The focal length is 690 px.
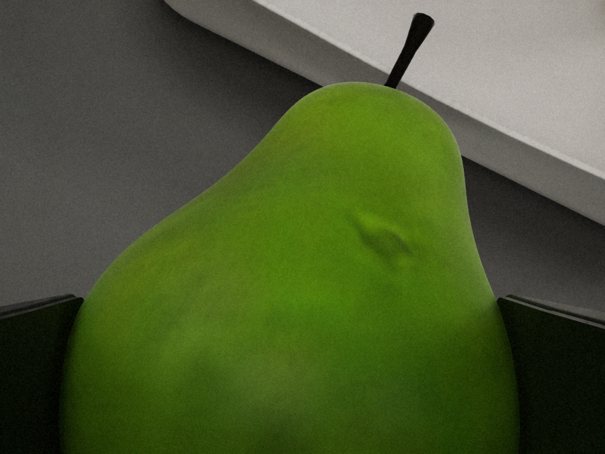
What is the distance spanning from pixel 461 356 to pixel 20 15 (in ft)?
0.764

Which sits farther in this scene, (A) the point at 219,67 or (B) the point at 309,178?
(A) the point at 219,67

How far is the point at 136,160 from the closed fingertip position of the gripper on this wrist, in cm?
16.3

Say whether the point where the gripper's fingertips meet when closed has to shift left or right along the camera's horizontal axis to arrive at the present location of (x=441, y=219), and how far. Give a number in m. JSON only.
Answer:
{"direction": "right", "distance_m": 0.023}

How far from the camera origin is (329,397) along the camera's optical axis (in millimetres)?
75

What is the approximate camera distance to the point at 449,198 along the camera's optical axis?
0.106 metres

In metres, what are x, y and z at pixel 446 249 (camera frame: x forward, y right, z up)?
(0.097, 0.020, -0.003)

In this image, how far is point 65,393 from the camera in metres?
0.091

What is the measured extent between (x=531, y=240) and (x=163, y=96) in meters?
0.148

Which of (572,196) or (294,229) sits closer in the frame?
(294,229)

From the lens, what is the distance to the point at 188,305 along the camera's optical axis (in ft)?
0.266

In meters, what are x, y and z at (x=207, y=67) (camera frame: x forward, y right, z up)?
(0.258, -0.036, 0.060)

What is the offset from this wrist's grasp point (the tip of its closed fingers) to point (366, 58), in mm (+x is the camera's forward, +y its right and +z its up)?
(64, 19, 56)

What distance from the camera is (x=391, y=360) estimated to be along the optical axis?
0.078m

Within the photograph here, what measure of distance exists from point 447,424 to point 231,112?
19.4 centimetres

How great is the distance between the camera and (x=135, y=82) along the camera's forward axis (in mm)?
256

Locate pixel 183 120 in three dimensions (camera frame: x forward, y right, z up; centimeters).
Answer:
(25.6, -4.4, 4.0)

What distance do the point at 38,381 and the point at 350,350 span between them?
40 millimetres

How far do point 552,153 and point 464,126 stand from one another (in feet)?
0.090

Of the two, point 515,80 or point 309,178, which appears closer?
point 309,178

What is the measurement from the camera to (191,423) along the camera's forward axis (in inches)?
2.98

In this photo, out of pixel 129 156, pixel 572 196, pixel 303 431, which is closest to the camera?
pixel 303 431

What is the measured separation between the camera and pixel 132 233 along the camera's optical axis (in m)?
0.253

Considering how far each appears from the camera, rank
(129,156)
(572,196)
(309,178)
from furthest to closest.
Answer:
(129,156), (572,196), (309,178)

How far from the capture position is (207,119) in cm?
25.6

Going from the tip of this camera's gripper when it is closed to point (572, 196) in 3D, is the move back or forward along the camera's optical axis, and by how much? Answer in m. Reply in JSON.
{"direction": "forward", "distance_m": 0.118}

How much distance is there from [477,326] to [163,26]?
0.204 meters
